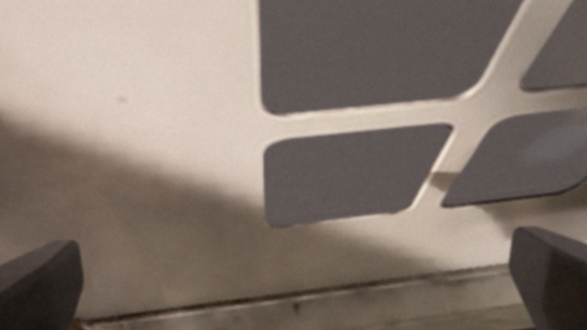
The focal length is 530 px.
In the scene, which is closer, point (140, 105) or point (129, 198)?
point (140, 105)

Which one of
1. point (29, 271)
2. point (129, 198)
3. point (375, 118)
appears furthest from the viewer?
point (129, 198)

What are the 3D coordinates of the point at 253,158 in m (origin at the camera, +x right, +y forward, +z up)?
(-0.016, 0.211, 0.003)

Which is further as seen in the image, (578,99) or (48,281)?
(578,99)

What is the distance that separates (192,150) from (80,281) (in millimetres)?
99

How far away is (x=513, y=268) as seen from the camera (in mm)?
109

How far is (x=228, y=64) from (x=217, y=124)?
3.3 centimetres

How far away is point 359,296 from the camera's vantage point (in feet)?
1.311

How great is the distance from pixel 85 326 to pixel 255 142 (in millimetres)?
248

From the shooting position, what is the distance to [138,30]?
141mm

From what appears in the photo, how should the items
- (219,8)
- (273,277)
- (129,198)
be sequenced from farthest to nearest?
1. (273,277)
2. (129,198)
3. (219,8)

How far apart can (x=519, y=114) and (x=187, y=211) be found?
150mm

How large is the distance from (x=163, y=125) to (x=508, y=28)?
0.117m

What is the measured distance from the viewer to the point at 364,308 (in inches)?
15.58

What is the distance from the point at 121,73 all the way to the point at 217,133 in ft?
0.149

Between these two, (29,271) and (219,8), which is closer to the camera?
(29,271)

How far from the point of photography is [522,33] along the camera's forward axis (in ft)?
0.544

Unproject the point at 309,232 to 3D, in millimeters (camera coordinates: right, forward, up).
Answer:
(9, 292, -37)

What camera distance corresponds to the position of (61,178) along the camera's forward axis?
0.667 feet

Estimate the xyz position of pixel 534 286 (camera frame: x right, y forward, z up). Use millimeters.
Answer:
(45, 100, -23)

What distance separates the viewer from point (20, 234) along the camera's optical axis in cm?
24.1

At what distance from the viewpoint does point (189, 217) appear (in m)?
0.252

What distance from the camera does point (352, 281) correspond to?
0.390m
